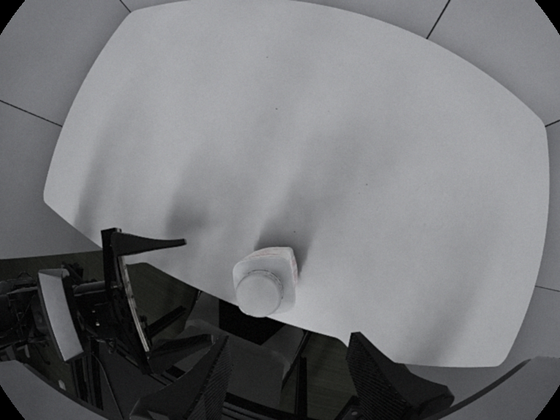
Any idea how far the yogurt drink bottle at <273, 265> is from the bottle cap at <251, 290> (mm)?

33 mm

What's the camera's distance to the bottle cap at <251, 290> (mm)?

179 mm

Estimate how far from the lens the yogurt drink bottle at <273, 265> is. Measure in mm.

202 mm

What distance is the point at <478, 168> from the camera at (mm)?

280 mm

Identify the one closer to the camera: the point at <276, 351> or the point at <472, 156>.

the point at <472, 156>

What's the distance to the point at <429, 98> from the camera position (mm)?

295 mm

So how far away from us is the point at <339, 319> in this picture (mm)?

289 mm

